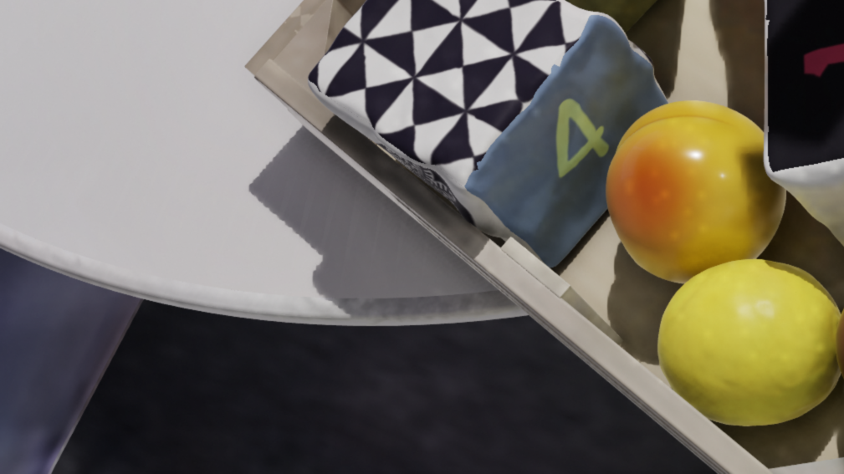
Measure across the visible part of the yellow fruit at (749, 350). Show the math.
Real span ~ 5.4 cm
Edges: (749, 259), (749, 426)
Span in pixels = 426 - 259 = 167 px
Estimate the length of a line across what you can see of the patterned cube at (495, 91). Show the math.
Real span ~ 7.8 cm
Edges: (423, 181), (568, 2)
Span in pixels = sqrt((568 - 423)**2 + (181 - 2)**2) = 230 px
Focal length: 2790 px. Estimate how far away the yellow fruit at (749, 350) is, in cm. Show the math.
Distance from the camera = focal length * real span / span in pixels = 2790 * 5.4 / 167 = 90.2 cm
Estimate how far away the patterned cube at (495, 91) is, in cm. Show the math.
Distance from the camera = focal length * real span / span in pixels = 2790 * 7.8 / 230 = 94.6 cm
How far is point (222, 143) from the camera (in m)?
1.06
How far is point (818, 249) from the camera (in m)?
0.94
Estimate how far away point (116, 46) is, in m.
1.11
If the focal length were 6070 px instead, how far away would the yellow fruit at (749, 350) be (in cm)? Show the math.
Distance from the camera = focal length * real span / span in pixels = 6070 * 5.4 / 167 = 196.3 cm
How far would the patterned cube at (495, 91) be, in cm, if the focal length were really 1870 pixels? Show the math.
Distance from the camera = focal length * real span / span in pixels = 1870 * 7.8 / 230 = 63.4 cm
